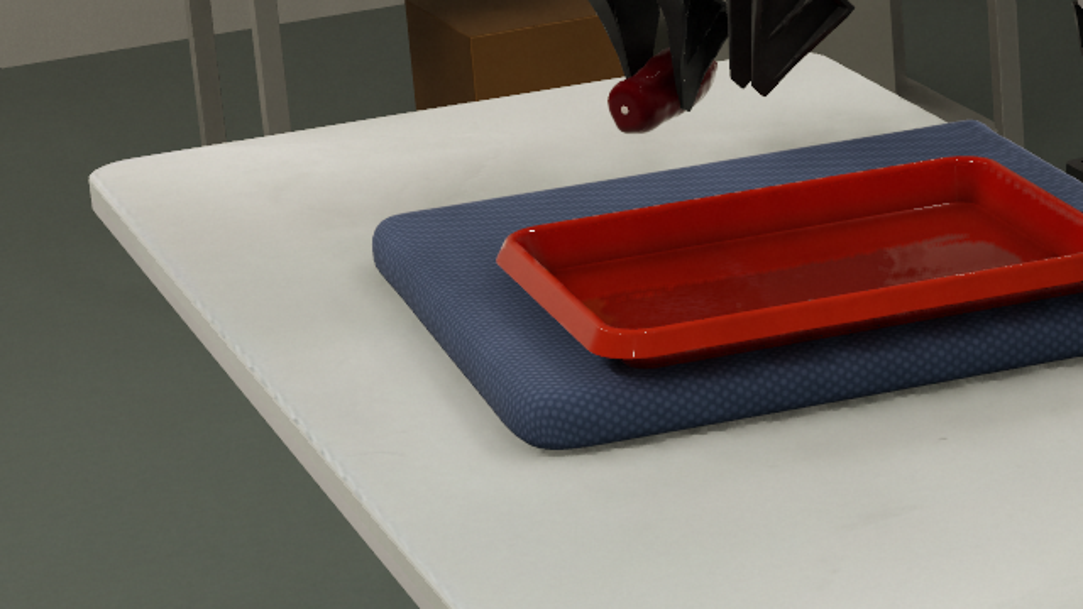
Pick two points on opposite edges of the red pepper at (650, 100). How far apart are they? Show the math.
True size ≈ 3.9 cm
Opposite edges: (635, 74), (663, 123)
Size in pixels = sqrt((663 - 635)^2 + (123 - 74)^2) = 56 px
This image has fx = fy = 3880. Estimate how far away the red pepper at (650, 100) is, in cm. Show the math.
Distance = focal length * true size / size in pixels = 3880 * 3.9 / 56 = 270.2 cm
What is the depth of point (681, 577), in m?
2.039
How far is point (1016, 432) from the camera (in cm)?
220.7
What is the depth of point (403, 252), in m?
2.552
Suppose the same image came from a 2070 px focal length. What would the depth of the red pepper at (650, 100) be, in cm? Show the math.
Distance = focal length * true size / size in pixels = 2070 * 3.9 / 56 = 144.2 cm
